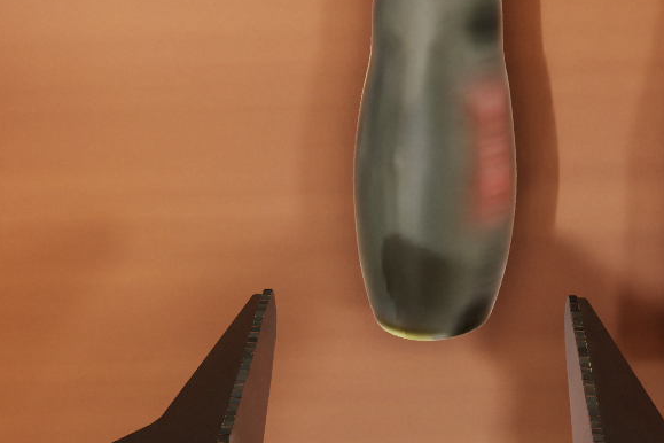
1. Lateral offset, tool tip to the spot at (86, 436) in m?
left by 0.059
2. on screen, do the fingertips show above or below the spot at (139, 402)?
above
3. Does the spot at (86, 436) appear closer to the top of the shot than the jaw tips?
no
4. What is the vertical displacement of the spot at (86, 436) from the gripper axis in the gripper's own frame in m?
down by 0.058
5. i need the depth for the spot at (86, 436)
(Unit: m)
0.217
